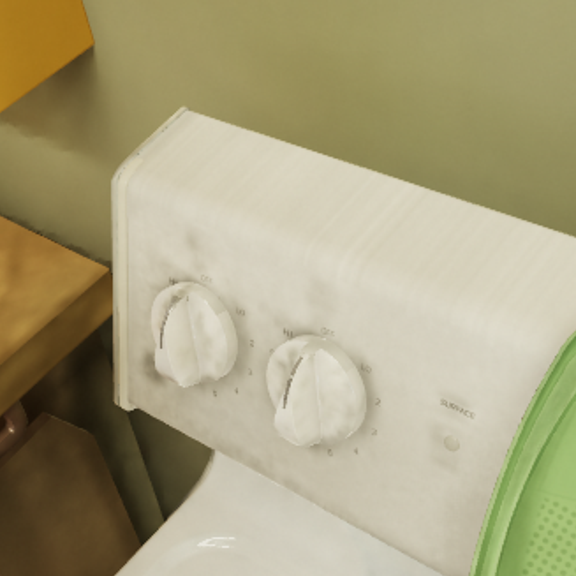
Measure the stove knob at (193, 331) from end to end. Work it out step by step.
Actual size ≈ 5.1 cm
Edges: (189, 281), (199, 383)
Size in the image = √((199 - 189)² + (383 - 281)²) = 102 px
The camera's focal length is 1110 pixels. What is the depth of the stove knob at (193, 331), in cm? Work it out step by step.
Depth = focal length · actual size / size in the image = 1110 · 5.1 / 102 = 55.5 cm
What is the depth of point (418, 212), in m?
0.478
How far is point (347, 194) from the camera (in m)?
0.496
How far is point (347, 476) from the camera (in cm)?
51.4
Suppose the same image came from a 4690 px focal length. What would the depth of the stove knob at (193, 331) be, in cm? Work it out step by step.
Depth = focal length · actual size / size in the image = 4690 · 5.1 / 102 = 234.5 cm
